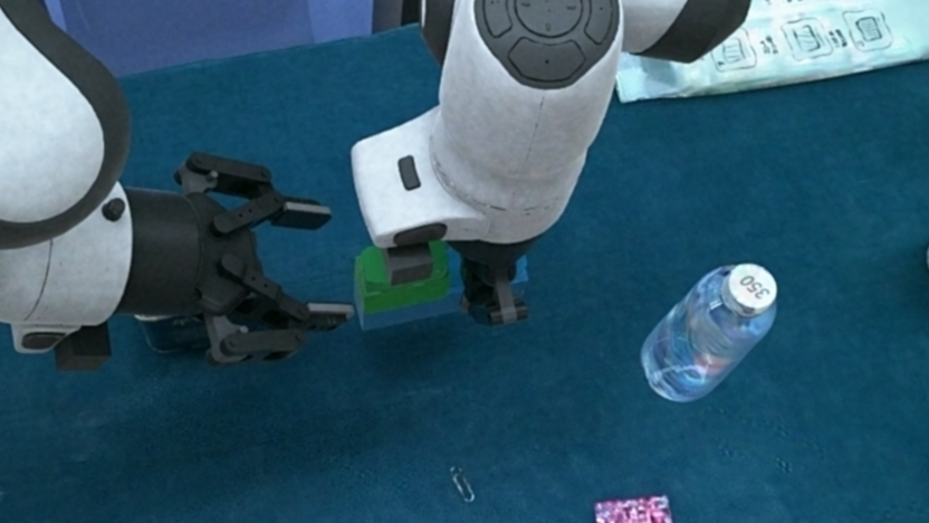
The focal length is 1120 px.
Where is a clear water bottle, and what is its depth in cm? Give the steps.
Location: (697, 329)
Edges: (674, 306), (736, 366)
Span in pixels = √((736 − 674)² + (366 − 306)²) = 86 px
Physical span ≈ 6.1 cm
Depth = focal length × physical span / span in pixels = 1120 × 6.1 / 86 = 79.4 cm
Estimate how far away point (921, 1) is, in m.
1.056
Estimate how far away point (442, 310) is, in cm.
83.2
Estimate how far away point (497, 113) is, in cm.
53.9
